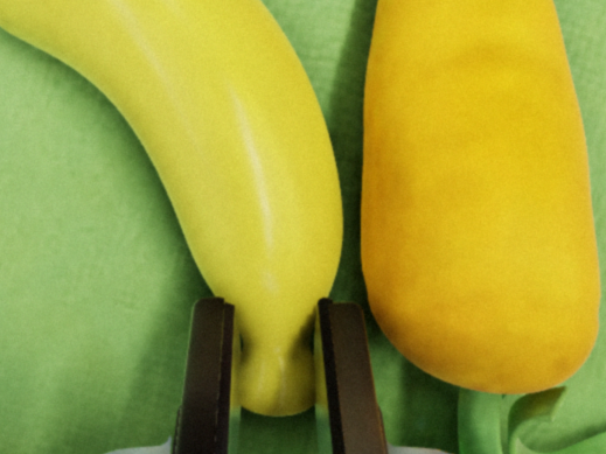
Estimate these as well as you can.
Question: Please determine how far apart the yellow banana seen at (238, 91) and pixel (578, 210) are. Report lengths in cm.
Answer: Pixel (578, 210) lies at a distance from the yellow banana seen at (238, 91) of about 5.1 centimeters.

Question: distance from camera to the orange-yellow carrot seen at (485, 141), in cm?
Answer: The orange-yellow carrot seen at (485, 141) is at a depth of 8.8 centimeters.

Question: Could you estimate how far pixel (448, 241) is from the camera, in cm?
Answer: From where the picture was taken, pixel (448, 241) is about 8.6 centimeters away.

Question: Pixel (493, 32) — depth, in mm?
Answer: From the viewpoint of this photo, pixel (493, 32) is 97 millimeters away.

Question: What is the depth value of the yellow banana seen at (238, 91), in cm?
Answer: From where the picture was taken, the yellow banana seen at (238, 91) is about 8.9 centimeters away.

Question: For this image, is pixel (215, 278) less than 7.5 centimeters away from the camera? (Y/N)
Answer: N

